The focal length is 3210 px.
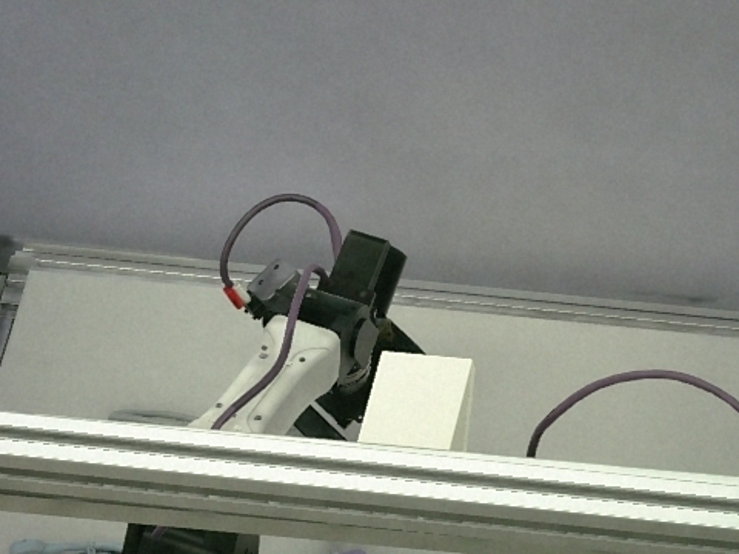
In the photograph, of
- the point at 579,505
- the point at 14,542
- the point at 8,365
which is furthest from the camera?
the point at 8,365

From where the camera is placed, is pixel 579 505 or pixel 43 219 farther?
pixel 43 219

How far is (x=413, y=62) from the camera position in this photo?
9.599 feet

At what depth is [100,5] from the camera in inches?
115.64

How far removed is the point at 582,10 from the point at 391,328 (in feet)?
1.084

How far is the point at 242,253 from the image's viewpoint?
316.4 centimetres

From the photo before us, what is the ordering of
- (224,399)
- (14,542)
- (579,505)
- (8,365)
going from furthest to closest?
(8,365) → (14,542) → (224,399) → (579,505)

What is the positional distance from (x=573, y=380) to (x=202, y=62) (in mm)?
463

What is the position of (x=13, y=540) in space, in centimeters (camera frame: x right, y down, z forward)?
(-32.4, 24.0, 293.0)

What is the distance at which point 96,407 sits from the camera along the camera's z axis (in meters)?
3.033

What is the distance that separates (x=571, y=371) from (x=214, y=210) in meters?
0.384

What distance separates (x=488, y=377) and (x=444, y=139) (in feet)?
0.766

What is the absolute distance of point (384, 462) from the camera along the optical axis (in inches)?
65.38

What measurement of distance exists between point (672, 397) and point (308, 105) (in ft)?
1.442

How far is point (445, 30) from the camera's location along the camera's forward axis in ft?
9.474

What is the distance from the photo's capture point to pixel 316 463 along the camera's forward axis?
1.670 m

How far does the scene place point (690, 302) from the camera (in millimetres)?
3118

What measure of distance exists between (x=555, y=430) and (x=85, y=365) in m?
0.454

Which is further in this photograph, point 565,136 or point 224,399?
point 565,136

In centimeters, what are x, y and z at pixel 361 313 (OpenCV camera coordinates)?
(-0.7, 3.0, 266.6)

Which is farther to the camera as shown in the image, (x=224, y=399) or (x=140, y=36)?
(x=140, y=36)

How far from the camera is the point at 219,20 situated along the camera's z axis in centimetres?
292.7

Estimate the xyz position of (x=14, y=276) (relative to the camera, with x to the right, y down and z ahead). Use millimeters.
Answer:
(-350, -1, 3172)
